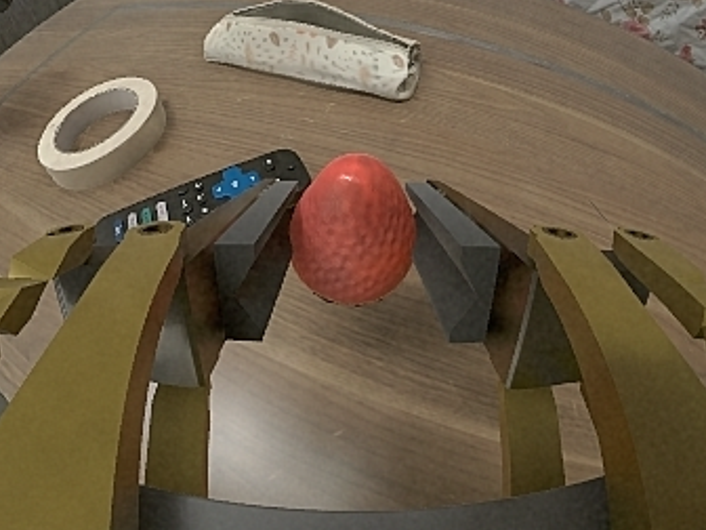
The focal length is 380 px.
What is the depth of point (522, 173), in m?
0.244
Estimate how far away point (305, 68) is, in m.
0.295
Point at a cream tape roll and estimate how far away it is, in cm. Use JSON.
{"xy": [87, 173], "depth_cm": 24.1}
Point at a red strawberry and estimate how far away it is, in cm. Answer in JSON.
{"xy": [345, 242], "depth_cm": 10.2}
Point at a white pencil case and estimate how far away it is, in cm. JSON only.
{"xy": [372, 64], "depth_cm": 27.7}
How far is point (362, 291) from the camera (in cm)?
11.4
